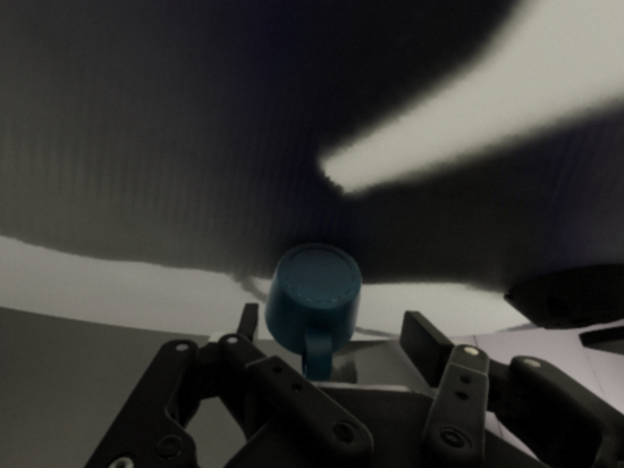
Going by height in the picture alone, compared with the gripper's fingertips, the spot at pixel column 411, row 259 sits higher.
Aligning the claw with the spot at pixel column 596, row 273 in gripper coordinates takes 0.171 metres right and 0.019 metres up.
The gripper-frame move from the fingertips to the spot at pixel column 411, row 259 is 0.055 metres right, 0.027 metres up and 0.024 metres forward.
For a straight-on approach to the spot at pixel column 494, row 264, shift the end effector 0.109 metres right and 0.024 metres up.
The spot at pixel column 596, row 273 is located 0.174 metres from the end effector's fingertips.
